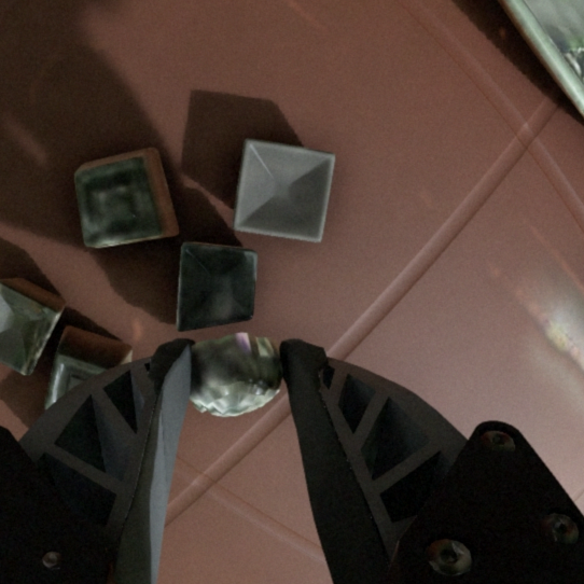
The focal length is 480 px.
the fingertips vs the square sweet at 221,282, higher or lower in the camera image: Lower.
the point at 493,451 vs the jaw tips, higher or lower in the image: Lower.
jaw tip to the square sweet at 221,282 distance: 2 centimeters.
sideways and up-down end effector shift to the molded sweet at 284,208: Right 1 centimeter and up 4 centimeters.
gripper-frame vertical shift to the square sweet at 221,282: Move the gripper 2 centimeters up.
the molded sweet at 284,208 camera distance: 12 centimeters.
